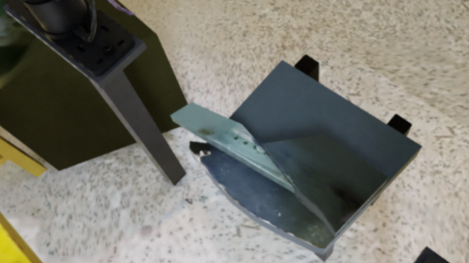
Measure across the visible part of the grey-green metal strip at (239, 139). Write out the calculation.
True size ~ 4.3 cm
Opposite edges: (231, 155), (246, 129)
Apparent size = sqrt((246 - 231)**2 + (155 - 129)**2) = 30 px
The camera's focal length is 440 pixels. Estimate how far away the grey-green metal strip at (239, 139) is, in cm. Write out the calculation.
Depth = focal length * true size / apparent size = 440 * 4.3 / 30 = 63.1 cm
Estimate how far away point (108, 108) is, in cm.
96.8
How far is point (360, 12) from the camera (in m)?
1.237
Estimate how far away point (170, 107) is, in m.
1.045
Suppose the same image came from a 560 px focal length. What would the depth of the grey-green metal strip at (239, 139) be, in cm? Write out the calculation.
Depth = focal length * true size / apparent size = 560 * 4.3 / 30 = 80.3 cm
